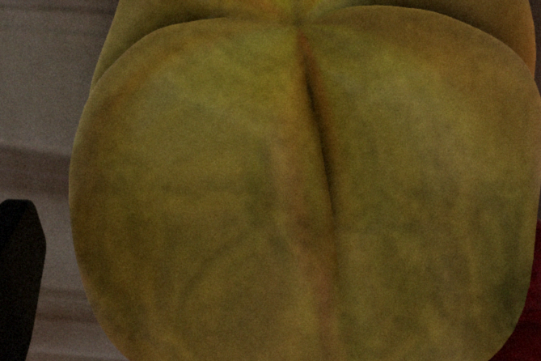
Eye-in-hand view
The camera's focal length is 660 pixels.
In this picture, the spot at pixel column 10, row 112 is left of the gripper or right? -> Left, judging by the image.
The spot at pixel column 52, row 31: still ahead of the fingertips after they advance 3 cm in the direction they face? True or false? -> True
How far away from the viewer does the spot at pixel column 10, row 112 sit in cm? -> About 15.1 cm from the camera.
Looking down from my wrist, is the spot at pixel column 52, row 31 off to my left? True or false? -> True
